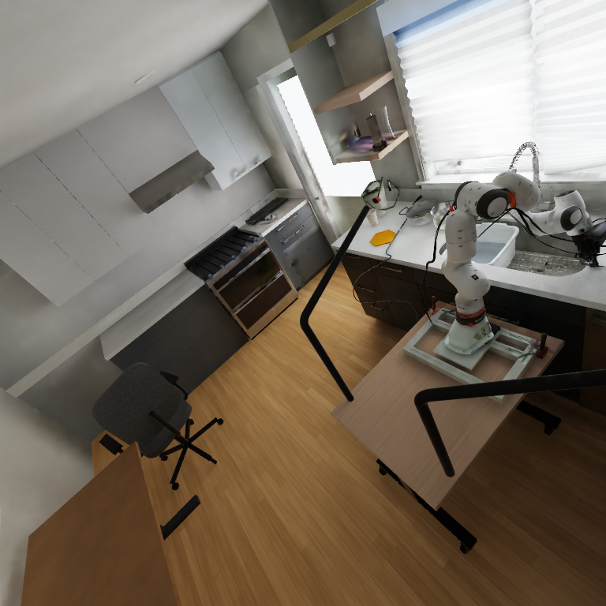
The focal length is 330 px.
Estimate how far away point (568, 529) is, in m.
1.513
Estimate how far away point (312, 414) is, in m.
2.608
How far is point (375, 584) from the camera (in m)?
1.674
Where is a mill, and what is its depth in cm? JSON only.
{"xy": [373, 121], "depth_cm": 198.2}
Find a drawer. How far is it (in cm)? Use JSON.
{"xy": [402, 274], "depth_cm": 216.9}
